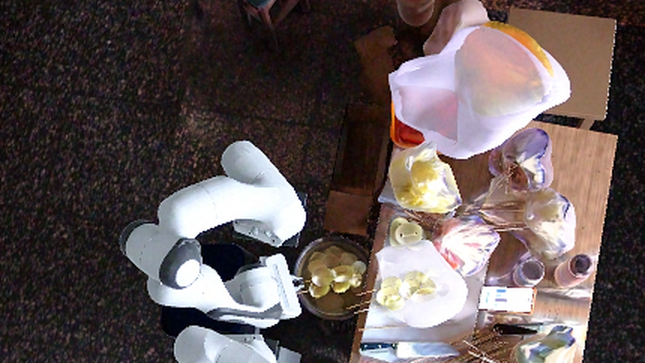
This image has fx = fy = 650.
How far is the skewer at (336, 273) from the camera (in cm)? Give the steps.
Actual span ≈ 18.3 cm
Edge pixels: (312, 278), (365, 269)
Apparent span = √((365 - 312)² + (278 - 269)²) = 54 px
Distance from the camera = focal length · actual span / apparent span = 650 · 18.3 / 54 = 220.3 cm
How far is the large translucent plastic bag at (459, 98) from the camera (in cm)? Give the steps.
Actual span ≈ 43.0 cm
Edge pixels: (412, 127), (542, 49)
Apparent span = √((542 - 412)² + (127 - 49)²) = 152 px
Distance from the camera = focal length · actual span / apparent span = 650 · 43.0 / 152 = 183.9 cm
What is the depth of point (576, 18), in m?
2.064
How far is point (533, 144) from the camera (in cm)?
178.3
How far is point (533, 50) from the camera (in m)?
1.698
